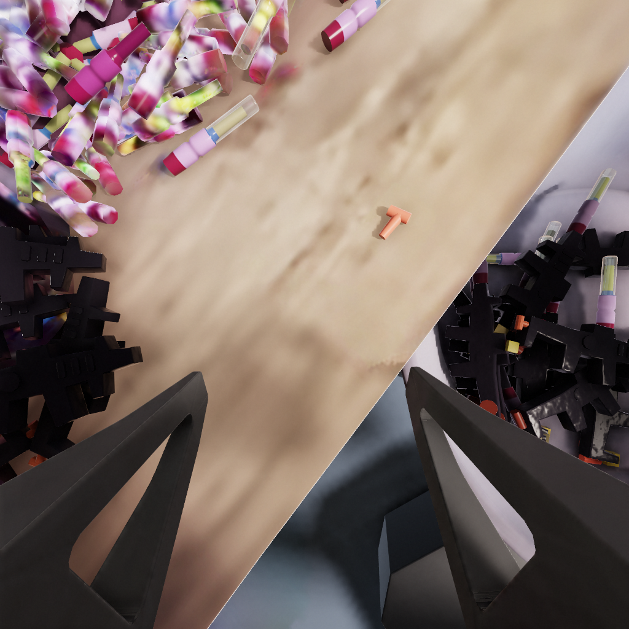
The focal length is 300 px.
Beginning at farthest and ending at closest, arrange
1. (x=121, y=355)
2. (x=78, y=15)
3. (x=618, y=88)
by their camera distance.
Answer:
(x=618, y=88), (x=78, y=15), (x=121, y=355)

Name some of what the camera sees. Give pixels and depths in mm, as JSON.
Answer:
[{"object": "small black toy gun", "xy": [603, 355], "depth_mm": 212}, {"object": "multicoloured tube", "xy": [24, 160], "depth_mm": 165}]

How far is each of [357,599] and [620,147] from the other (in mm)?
1059

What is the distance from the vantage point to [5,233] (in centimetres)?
15.8

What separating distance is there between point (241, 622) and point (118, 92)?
1.205 m

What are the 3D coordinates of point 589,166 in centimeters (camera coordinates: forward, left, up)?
(25.2, -23.5, 12.6)

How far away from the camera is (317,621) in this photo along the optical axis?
0.801 meters

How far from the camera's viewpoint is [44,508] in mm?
47

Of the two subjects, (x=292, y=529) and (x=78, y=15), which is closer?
(x=78, y=15)

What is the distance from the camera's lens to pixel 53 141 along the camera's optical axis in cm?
19.0

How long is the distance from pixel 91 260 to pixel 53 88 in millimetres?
110

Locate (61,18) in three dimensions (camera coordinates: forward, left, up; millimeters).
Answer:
(159, 137, 160)

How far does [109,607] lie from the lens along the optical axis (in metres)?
0.060

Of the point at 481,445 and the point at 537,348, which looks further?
the point at 537,348

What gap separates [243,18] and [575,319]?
338 mm

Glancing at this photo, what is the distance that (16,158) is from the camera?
0.163 m

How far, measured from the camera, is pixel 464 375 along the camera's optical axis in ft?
0.762

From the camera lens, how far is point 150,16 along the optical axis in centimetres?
16.4
